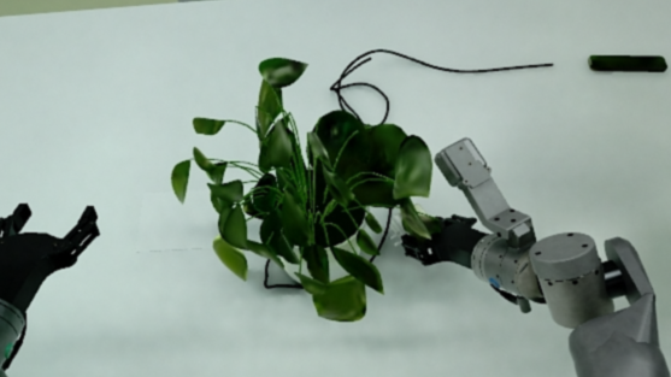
Query: Point (199, 81) — depth?
(A) 604 mm (B) 1077 mm
Result: (B) 1077 mm
Query: The green potted plant at (324, 245) — depth?
(A) 2771 mm (B) 5430 mm (C) 1414 mm (D) 721 mm
Result: (D) 721 mm
Query: Point (156, 363) — depth?
(A) 353 mm (B) 755 mm (C) 1616 mm
Result: (B) 755 mm
Query: The dark rectangular bar at (639, 62) — depth?
(A) 505 mm (B) 345 mm (C) 1078 mm (D) 738 mm
Result: (C) 1078 mm
Query: Point (166, 287) — depth?
(A) 585 mm (B) 822 mm (C) 417 mm
Result: (B) 822 mm
Query: Point (189, 6) — depth?
(A) 1211 mm (B) 264 mm (C) 565 mm (D) 123 mm
Result: (A) 1211 mm
